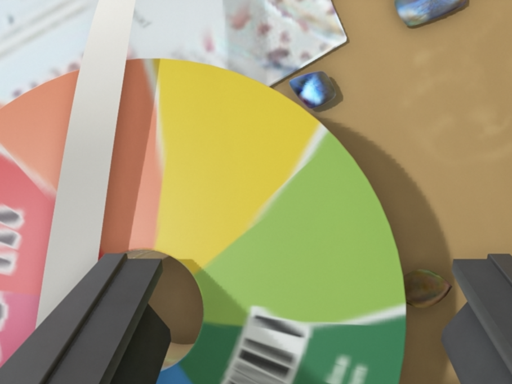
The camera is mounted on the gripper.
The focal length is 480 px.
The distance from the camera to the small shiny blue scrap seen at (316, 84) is 14.8 cm.
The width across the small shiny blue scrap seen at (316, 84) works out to 1.1 cm.
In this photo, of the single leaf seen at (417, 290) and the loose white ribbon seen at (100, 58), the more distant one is the single leaf.
